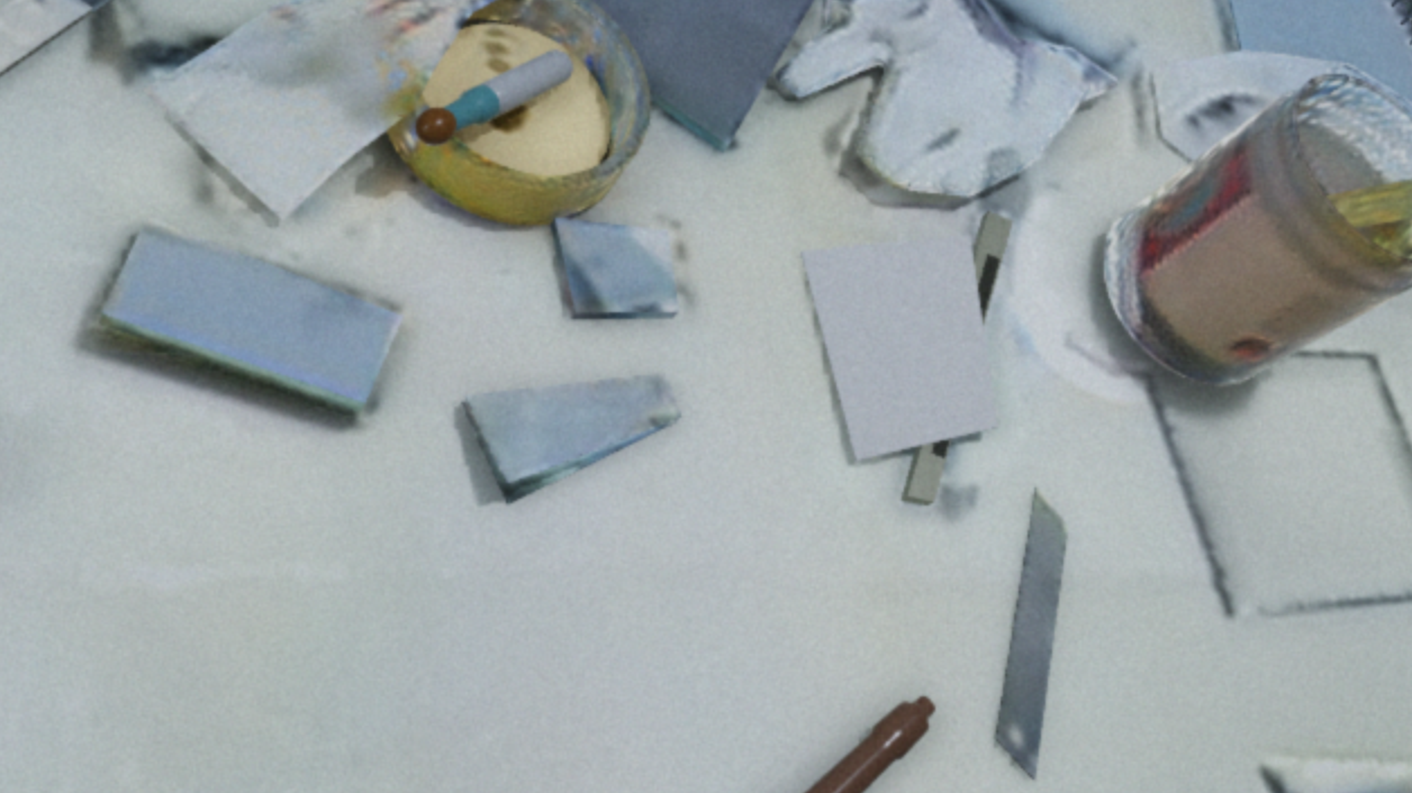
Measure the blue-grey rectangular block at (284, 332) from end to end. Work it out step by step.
True size ≈ 7.5 cm
Edge pixels: (123, 269), (379, 370)
Apparent size = √((379 - 123)² + (370 - 269)²) = 275 px
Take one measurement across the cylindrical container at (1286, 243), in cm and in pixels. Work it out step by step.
True size ≈ 7.9 cm
Edge pixels: (1225, 137), (1335, 329)
Apparent size = √((1335 - 1225)² + (329 - 137)²) = 221 px
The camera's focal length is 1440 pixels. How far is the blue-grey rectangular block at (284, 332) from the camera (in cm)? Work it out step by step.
Depth = focal length × true size / apparent size = 1440 × 7.5 / 275 = 39.3 cm
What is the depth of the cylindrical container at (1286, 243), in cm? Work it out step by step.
Depth = focal length × true size / apparent size = 1440 × 7.9 / 221 = 51.5 cm
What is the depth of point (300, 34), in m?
0.443
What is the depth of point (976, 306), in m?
0.521
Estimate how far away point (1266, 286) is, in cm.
50.3
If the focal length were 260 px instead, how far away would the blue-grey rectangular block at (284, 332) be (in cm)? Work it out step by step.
Depth = focal length × true size / apparent size = 260 × 7.5 / 275 = 7.1 cm
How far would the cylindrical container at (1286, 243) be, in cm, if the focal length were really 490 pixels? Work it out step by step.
Depth = focal length × true size / apparent size = 490 × 7.9 / 221 = 17.5 cm
